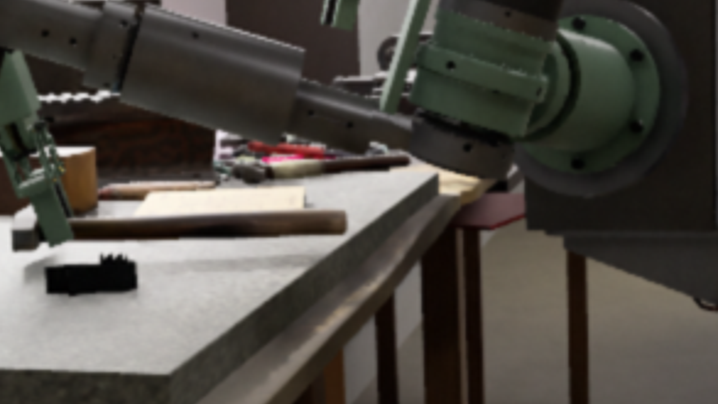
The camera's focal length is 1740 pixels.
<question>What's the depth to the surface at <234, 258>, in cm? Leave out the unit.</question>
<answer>155</answer>
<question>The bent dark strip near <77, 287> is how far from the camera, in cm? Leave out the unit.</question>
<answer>141</answer>
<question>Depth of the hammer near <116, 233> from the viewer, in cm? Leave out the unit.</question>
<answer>153</answer>
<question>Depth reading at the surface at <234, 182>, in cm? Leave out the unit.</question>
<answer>204</answer>
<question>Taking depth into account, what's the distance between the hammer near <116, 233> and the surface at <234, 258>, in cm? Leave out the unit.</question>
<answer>11</answer>
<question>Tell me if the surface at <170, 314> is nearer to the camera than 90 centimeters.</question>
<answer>nope</answer>
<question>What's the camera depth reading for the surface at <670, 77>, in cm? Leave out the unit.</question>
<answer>141</answer>
